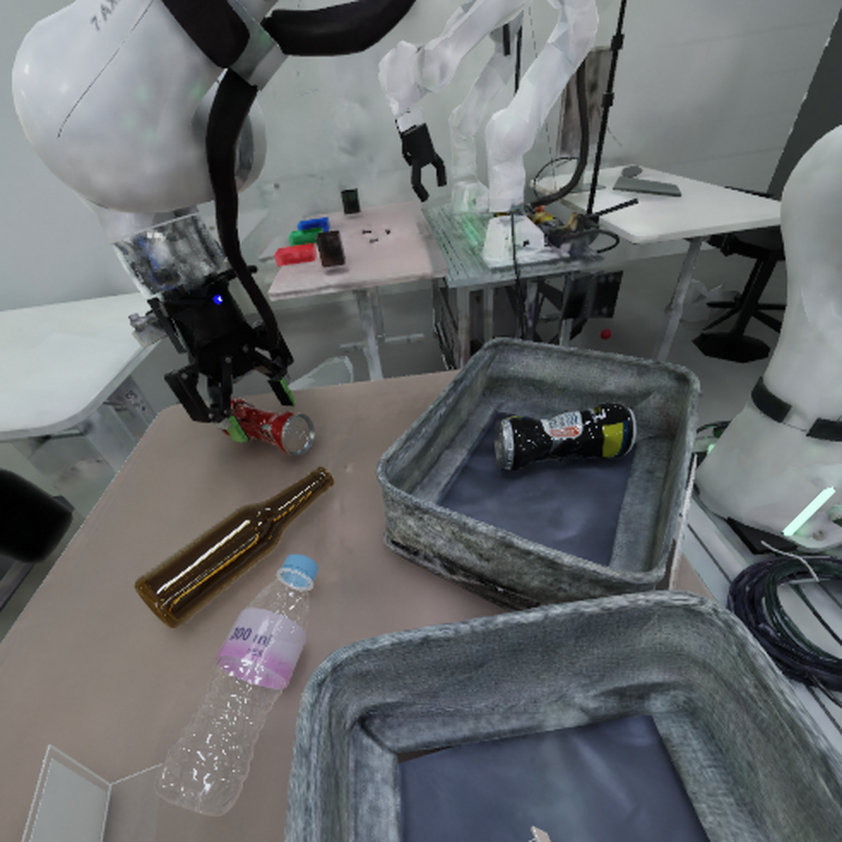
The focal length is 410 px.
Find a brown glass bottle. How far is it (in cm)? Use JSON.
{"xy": [187, 596], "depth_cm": 33.2}
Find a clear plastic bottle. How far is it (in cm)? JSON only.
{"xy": [197, 781], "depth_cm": 22.8}
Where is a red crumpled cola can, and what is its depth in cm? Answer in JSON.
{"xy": [286, 426], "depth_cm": 47.9}
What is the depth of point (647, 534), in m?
0.353
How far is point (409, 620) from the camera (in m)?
0.335
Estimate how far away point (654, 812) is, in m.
0.230
